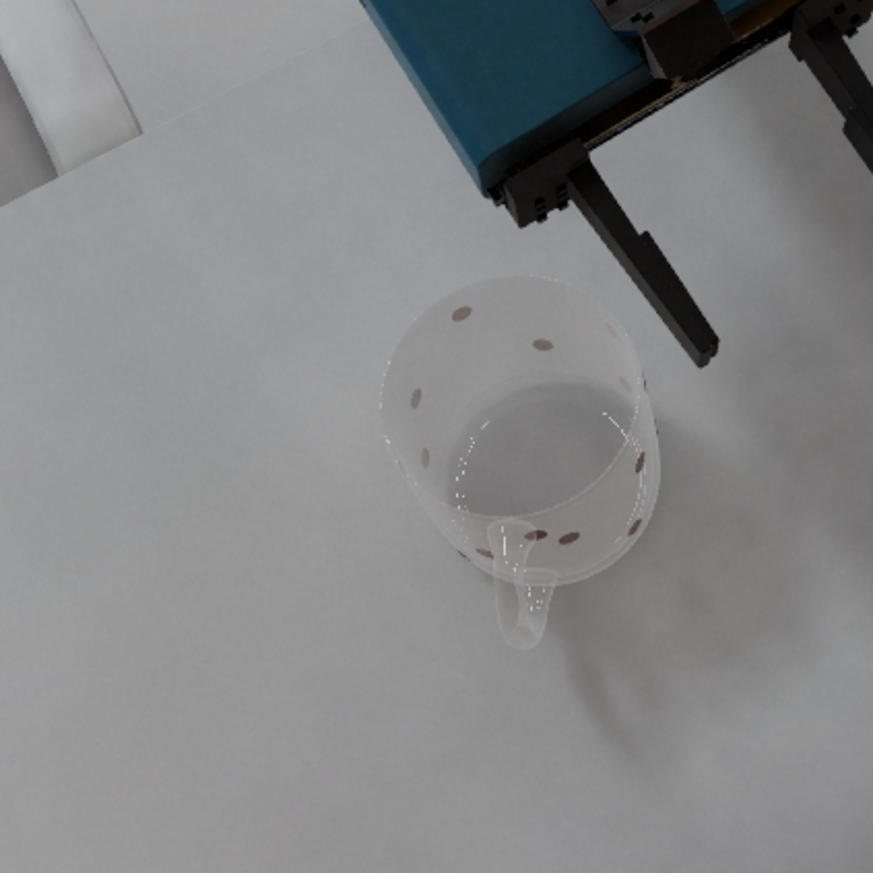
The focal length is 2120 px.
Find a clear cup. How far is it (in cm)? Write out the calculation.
Location: (488, 364)
Edges: (445, 295), (614, 563)
Span in pixels = √((614 − 445)² + (563 − 295)²) = 317 px
Real span ≈ 11.4 cm
Depth = focal length × real span ÷ span in pixels = 2120 × 11.4 ÷ 317 = 76.2 cm
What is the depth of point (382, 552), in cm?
79.8
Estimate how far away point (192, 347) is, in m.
0.857
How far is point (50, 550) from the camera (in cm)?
83.1
